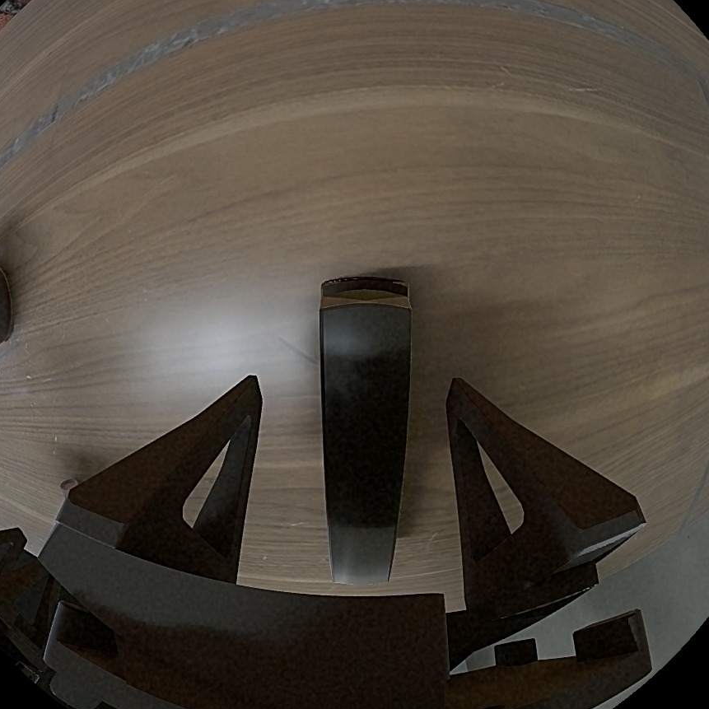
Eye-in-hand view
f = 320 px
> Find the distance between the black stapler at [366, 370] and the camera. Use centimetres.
Around 9.8 cm.
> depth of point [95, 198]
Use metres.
Its depth is about 0.128 m.
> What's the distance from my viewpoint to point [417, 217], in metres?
Estimated at 0.132 m.
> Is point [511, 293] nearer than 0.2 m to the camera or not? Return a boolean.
true
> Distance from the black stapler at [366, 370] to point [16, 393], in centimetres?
Around 29.8 cm, point to point.
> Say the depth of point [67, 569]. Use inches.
The depth is 1.2 in.
